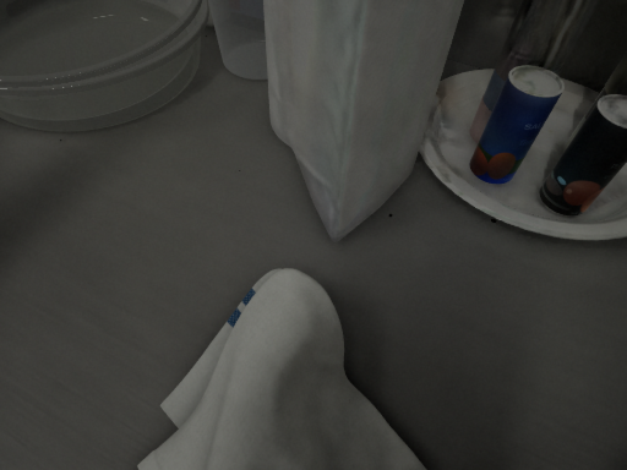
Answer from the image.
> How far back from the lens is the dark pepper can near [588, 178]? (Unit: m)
0.315 m.
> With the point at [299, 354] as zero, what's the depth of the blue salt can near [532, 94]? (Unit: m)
0.080 m.
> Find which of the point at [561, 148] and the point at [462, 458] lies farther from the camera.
The point at [561, 148].
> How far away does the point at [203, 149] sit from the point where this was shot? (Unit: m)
0.386 m.
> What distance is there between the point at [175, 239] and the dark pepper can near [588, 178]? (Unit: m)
0.316 m.
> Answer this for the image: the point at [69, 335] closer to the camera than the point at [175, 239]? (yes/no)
Yes.
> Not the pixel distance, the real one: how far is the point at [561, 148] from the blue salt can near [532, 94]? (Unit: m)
0.132 m.
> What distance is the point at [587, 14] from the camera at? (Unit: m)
0.294 m.
